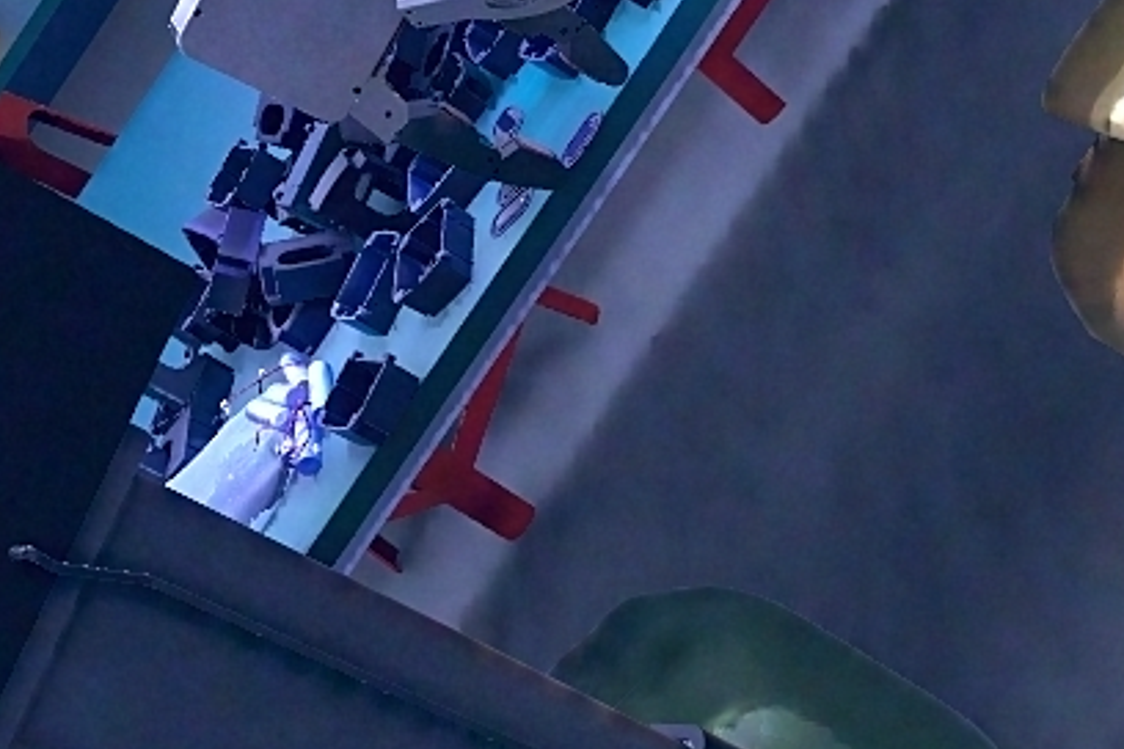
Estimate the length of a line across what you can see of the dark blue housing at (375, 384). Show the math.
Physical size ≈ 7.0 cm
Edges: (347, 440), (391, 354)
Size in pixels = √((391 - 347)² + (440 - 354)²) = 97 px
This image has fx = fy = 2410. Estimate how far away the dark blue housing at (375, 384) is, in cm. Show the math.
Distance = focal length · physical size / size in pixels = 2410 · 7.0 / 97 = 173.9 cm
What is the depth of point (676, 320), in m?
3.161
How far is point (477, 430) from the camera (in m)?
3.194
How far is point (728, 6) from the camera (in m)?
1.822
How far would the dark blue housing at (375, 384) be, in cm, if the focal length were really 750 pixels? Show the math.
Distance = focal length · physical size / size in pixels = 750 · 7.0 / 97 = 54.1 cm
